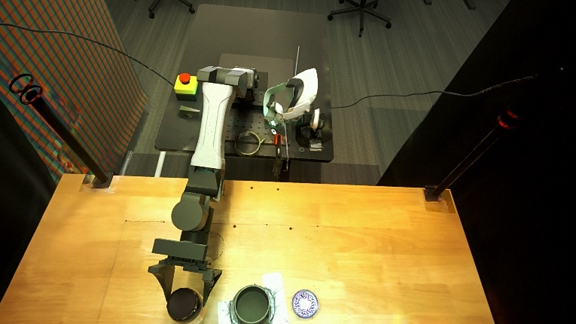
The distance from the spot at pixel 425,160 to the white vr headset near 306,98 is 56 centimetres.
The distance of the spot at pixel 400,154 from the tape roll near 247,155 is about 68 centimetres.
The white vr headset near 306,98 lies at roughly 89 centimetres from the camera.
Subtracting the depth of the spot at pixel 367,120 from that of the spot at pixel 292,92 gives -111 centimetres.
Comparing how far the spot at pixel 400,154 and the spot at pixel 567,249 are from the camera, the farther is the spot at pixel 400,154.
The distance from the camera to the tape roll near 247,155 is 100 centimetres.
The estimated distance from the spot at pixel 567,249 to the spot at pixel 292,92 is 93 centimetres.
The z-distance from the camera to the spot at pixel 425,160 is 114 centimetres.
